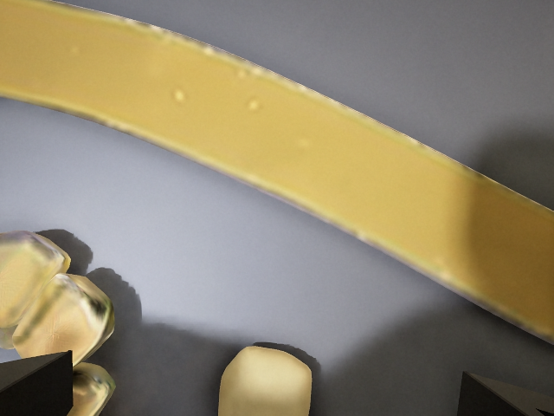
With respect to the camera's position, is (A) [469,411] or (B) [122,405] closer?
(A) [469,411]

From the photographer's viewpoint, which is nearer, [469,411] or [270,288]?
[469,411]

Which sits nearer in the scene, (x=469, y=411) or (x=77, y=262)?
(x=469, y=411)

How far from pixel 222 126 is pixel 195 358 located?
0.185 ft

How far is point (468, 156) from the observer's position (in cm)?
15.2

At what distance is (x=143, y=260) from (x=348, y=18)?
0.262 feet

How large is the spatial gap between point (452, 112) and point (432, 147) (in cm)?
1.1

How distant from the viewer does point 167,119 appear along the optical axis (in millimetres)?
148

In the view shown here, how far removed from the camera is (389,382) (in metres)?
0.15

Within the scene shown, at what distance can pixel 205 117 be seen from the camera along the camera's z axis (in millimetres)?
149

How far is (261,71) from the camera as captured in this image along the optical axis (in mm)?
150

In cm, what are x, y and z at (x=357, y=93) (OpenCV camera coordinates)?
(2.0, -2.9, 15.3)

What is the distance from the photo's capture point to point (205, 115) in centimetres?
14.9

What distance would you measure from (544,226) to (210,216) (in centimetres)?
8.2

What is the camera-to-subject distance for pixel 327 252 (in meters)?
0.15

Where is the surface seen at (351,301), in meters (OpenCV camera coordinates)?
(0.018, 0.023, 0.148)

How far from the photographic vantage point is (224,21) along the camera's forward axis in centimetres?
15.4
